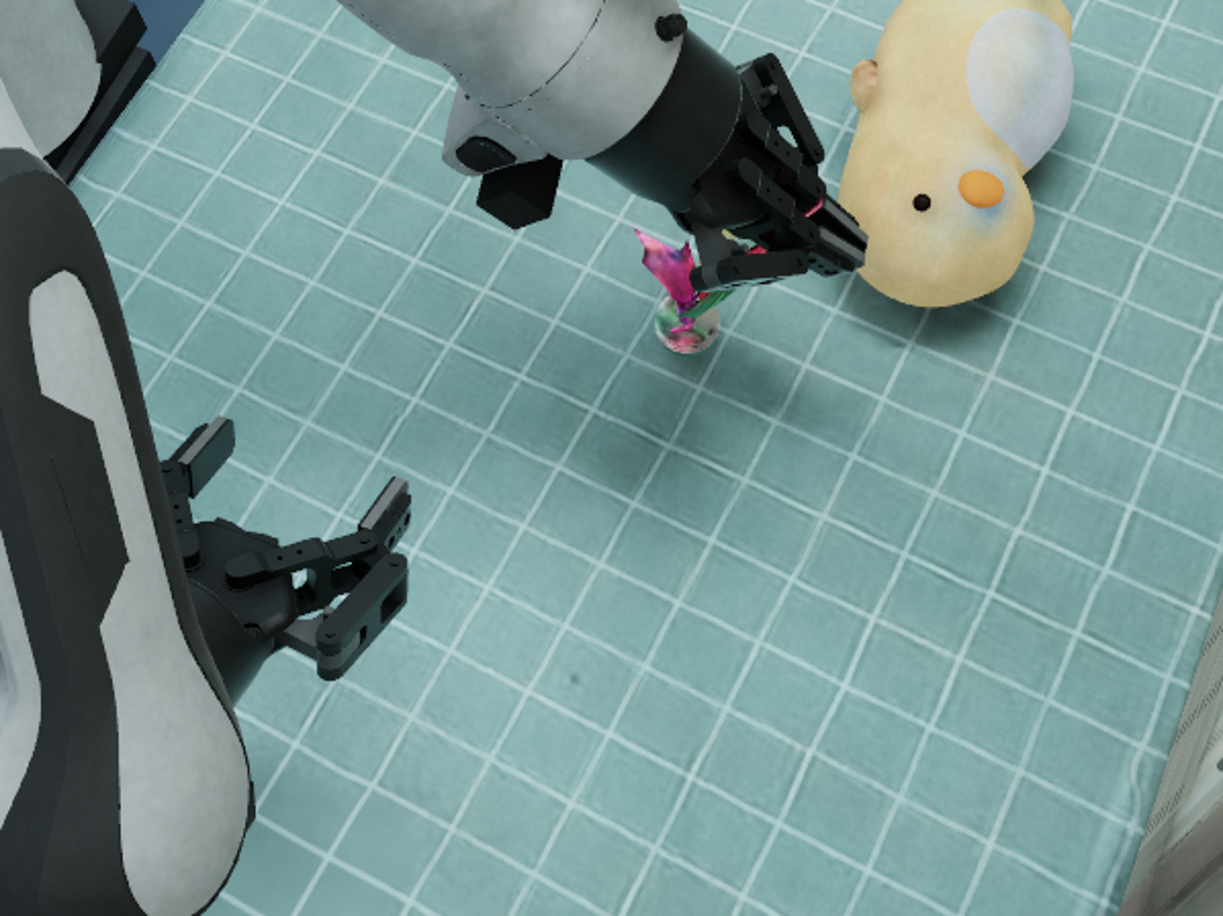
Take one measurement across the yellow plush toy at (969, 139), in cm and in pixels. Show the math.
Physical span ≈ 10.5 cm
Endpoints: (855, 103), (1037, 161)
Span in pixels = √((1037 - 855)² + (161 - 103)²) = 191 px
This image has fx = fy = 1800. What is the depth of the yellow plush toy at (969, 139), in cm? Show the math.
Depth = focal length × physical span / span in pixels = 1800 × 10.5 / 191 = 99.0 cm
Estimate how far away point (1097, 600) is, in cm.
92.7
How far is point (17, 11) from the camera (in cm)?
103.5
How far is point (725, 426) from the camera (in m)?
0.991
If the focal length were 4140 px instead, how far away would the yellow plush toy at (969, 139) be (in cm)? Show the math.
Depth = focal length × physical span / span in pixels = 4140 × 10.5 / 191 = 227.6 cm
